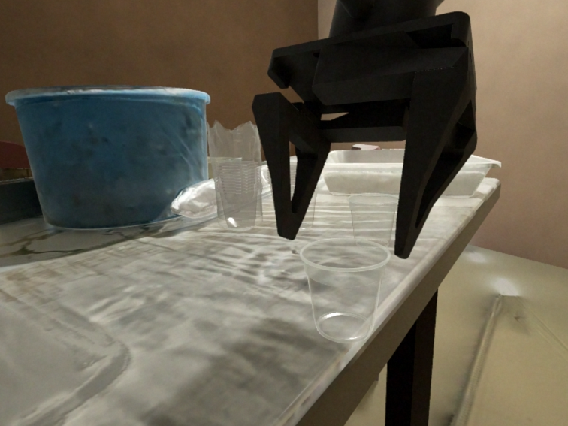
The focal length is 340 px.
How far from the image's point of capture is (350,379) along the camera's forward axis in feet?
0.554

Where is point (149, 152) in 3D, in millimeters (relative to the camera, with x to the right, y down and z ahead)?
(-160, -73, 408)

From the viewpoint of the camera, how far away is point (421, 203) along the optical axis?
0.551ft

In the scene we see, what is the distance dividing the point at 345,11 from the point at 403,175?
9.8 centimetres

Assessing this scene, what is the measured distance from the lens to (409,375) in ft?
2.081

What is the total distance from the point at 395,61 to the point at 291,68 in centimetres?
6.7

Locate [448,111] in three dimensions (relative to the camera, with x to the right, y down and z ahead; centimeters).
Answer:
(6.6, -4.0, 13.5)

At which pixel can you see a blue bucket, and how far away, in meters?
(149,161), 0.409 meters

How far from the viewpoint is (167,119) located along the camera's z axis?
0.416 m

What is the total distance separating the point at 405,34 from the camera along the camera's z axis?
15.1 cm

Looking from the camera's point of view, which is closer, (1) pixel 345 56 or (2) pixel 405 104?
(1) pixel 345 56

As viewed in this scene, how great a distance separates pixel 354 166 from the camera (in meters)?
0.517

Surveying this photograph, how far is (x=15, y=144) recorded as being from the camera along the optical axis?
124.1 centimetres

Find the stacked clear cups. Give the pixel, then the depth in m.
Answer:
(242, 146), 0.349 m

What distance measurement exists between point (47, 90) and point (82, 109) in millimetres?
36

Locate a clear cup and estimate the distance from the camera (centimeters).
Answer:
(345,300), 16.5 centimeters

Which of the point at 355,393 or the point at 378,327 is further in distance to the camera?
the point at 378,327

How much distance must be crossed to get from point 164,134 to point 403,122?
1.023 feet

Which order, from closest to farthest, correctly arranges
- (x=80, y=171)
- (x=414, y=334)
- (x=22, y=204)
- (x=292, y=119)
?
(x=292, y=119)
(x=80, y=171)
(x=22, y=204)
(x=414, y=334)

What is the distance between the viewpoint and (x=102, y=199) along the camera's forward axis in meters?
0.399
